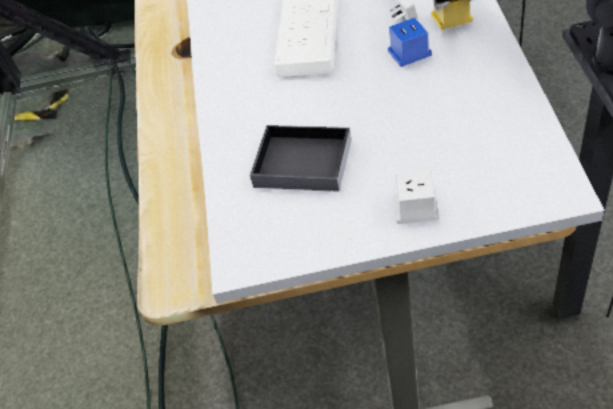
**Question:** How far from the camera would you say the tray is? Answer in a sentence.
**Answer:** From where the picture was taken, the tray is about 40.1 in away.

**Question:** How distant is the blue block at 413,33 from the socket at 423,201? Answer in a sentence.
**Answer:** The vector from the socket at 423,201 to the blue block at 413,33 has a length of 13.0 in.

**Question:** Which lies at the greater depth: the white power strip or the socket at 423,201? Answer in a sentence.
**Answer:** Depth comparison of the white power strip and the socket at 423,201: the farther is the white power strip.

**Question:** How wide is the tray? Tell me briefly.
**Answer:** Edge to edge, the tray spans about 4.9 in.

